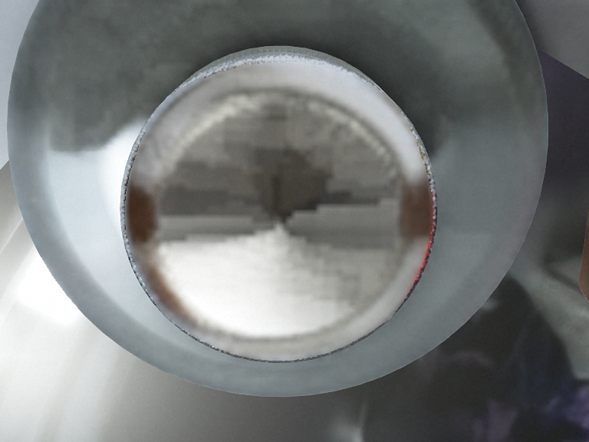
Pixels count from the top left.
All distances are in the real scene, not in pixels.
The point at x=71, y=1 and the point at x=308, y=267 sit about 2 in from each other.
Seen from the camera, the point at x=308, y=267 lies at a depth of 3 in.
In this image, the depth of the point at x=64, y=54 is roughly 4 in.
The depth of the point at x=145, y=83 is 4 in.
A string stretched from the point at x=207, y=361 to the point at x=392, y=359 would measure 1 in.
